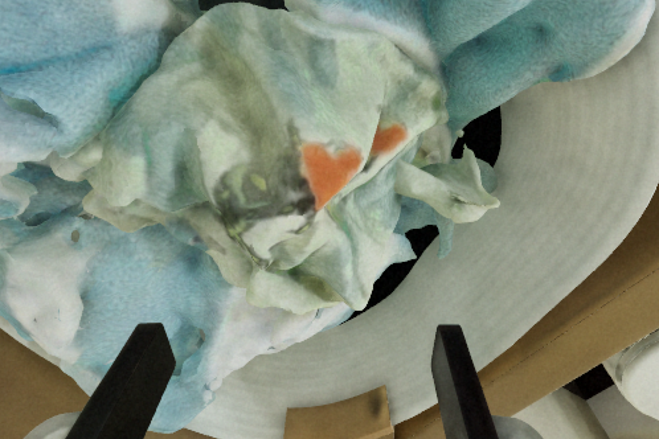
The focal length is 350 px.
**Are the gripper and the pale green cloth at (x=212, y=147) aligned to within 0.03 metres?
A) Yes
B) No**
B) No

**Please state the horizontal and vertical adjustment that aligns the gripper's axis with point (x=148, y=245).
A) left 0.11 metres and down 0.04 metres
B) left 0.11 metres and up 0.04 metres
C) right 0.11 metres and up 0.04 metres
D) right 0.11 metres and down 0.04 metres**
A) left 0.11 metres and down 0.04 metres

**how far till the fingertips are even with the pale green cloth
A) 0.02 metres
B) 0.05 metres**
B) 0.05 metres

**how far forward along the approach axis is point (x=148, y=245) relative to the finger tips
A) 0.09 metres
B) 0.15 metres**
A) 0.09 metres

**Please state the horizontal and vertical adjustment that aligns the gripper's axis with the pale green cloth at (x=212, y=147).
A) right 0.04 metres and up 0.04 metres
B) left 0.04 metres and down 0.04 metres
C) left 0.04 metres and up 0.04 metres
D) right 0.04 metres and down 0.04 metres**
C) left 0.04 metres and up 0.04 metres

